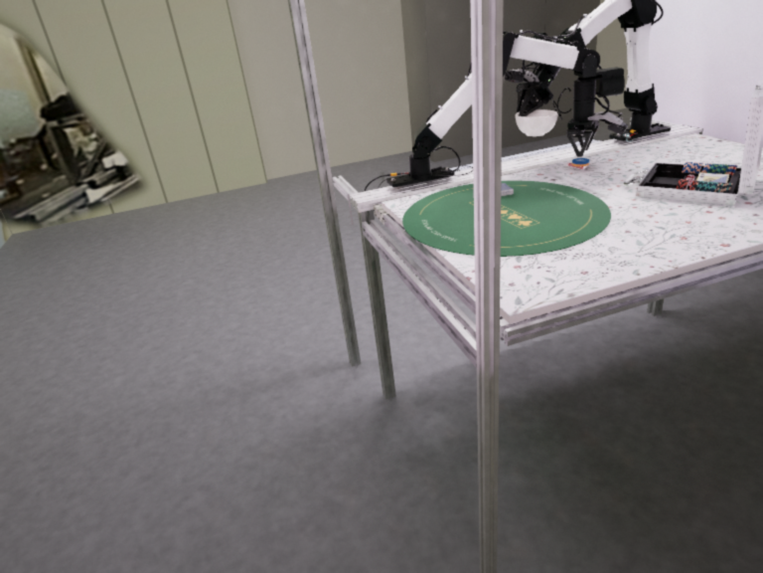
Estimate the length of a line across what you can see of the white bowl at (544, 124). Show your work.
True size ≈ 10.7 cm
Edge pixels: (516, 122), (555, 122)
Size in pixels = 555 − 516 = 39 px
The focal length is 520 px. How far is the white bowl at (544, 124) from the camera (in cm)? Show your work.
Distance = focal length × true size ÷ size in pixels = 520 × 10.7 ÷ 39 = 142.7 cm
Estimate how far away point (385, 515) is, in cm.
144.8
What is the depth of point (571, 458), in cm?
155.2
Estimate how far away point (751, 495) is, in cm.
137.9
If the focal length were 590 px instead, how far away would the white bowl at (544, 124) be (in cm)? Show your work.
Distance = focal length × true size ÷ size in pixels = 590 × 10.7 ÷ 39 = 161.9 cm
